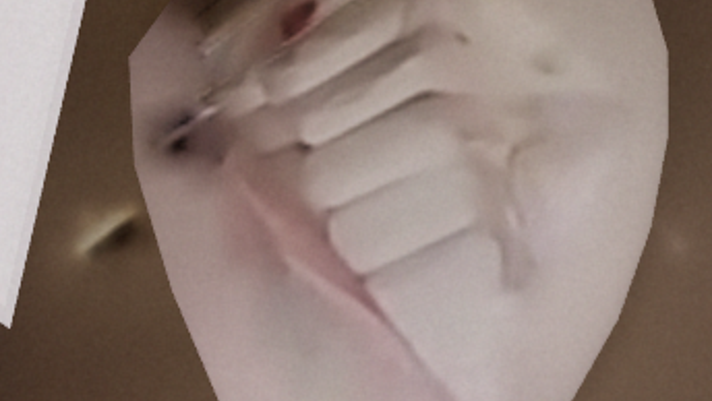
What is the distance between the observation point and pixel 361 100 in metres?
0.807

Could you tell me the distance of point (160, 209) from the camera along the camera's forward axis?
83.8 cm

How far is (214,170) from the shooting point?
817 mm

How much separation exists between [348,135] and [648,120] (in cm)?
20.6

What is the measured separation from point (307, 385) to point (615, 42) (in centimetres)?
31.3

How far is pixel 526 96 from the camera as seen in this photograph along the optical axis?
810mm

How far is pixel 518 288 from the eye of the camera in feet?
2.607

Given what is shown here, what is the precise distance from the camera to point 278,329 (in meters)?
0.804

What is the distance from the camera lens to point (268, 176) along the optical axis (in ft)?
2.647

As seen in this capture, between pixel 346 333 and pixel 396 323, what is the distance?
34 mm

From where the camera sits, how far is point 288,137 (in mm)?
809

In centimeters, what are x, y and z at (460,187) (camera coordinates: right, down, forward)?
(7.0, -0.9, 80.1)

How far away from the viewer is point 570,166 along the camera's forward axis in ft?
2.645

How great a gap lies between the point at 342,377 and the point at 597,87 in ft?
0.853

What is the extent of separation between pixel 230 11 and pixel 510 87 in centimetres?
20.1

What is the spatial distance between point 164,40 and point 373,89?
157mm

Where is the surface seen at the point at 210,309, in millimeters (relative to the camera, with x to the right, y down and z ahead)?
(-100, 75, 821)

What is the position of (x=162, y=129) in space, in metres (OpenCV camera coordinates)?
(-0.135, -0.050, 0.836)
